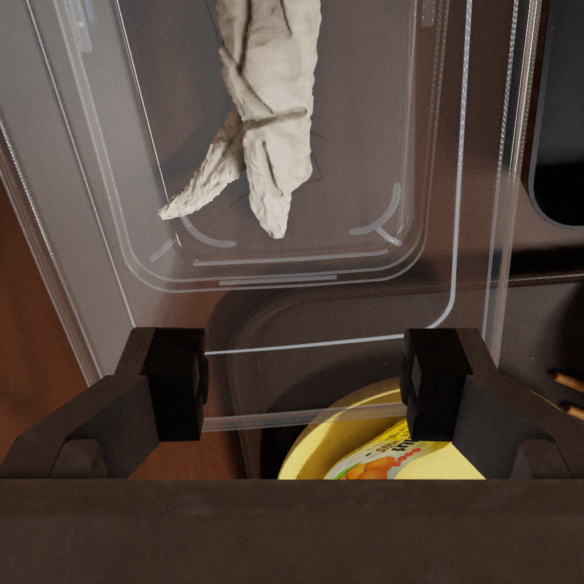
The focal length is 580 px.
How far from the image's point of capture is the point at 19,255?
283mm

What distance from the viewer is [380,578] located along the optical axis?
0.064 m

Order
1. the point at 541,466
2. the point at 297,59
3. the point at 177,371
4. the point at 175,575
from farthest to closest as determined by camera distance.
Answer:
the point at 297,59 > the point at 177,371 > the point at 541,466 > the point at 175,575

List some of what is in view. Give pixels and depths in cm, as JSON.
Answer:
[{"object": "crumpled white tissue", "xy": [264, 73], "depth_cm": 20.2}]

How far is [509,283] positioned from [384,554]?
224 millimetres

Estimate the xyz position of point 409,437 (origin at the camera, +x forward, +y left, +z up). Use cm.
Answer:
(31.5, -6.4, -7.9)

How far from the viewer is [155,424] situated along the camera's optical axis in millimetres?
113

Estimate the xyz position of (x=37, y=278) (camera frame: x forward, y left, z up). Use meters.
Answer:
(0.290, 0.127, 0.007)

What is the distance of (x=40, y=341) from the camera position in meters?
0.312

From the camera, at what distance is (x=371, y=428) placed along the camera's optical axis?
0.335 m

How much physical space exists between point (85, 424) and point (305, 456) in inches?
10.50

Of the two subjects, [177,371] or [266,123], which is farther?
[266,123]

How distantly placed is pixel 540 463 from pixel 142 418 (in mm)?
69

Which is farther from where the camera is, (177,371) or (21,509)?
(177,371)

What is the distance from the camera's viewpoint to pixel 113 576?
0.210ft

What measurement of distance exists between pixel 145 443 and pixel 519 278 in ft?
0.679

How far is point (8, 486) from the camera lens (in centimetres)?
7.5

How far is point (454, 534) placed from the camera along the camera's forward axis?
2.69 inches
